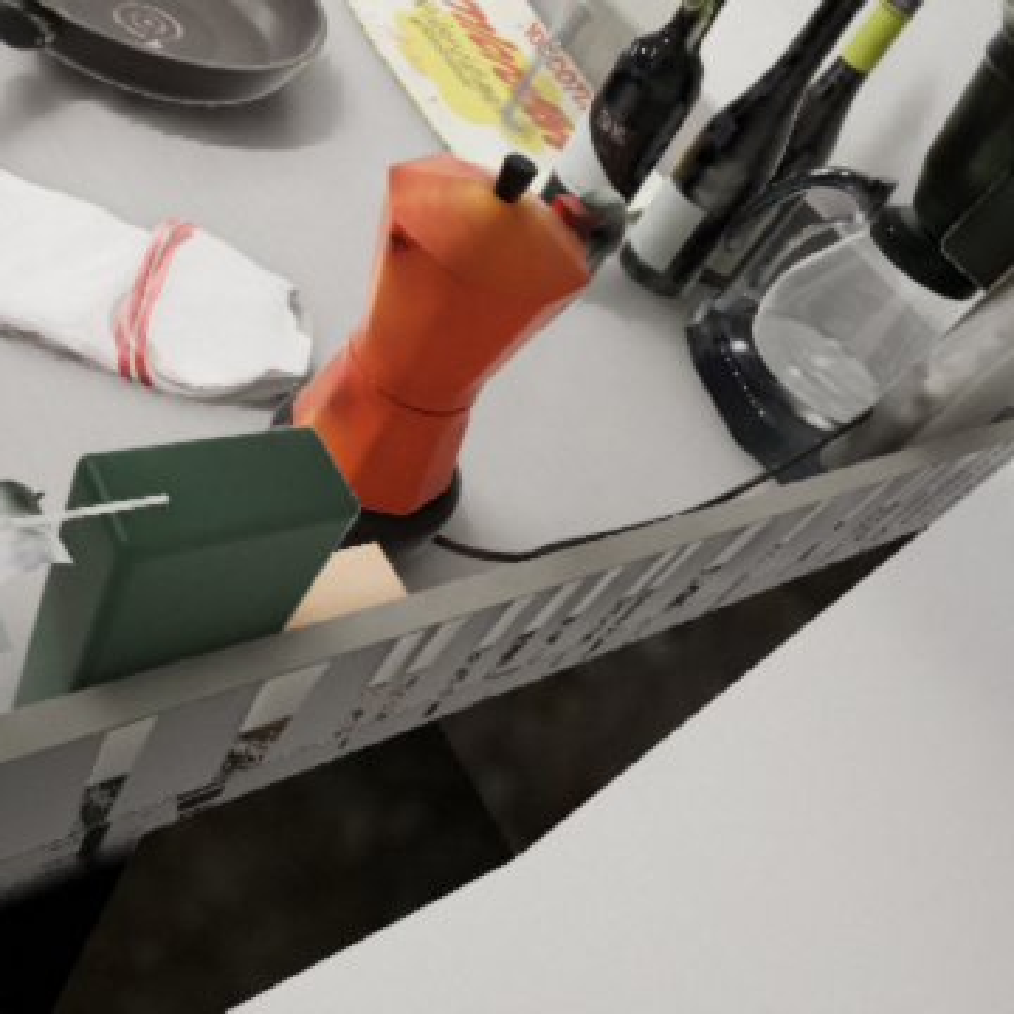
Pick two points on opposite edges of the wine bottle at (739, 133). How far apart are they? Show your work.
True size ≈ 7.0 cm
Endpoints: (715, 115), (779, 163)
Size in pixels = √((779 - 715)² + (163 - 115)²) = 80 px
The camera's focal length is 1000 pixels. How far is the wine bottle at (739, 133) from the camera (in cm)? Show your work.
Distance = focal length · true size / size in pixels = 1000 · 7.0 / 80 = 87.5 cm
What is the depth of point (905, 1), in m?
0.830
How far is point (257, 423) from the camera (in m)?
0.652
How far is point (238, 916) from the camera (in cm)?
137.1
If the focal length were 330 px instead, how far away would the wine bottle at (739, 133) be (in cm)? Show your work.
Distance = focal length · true size / size in pixels = 330 · 7.0 / 80 = 28.9 cm
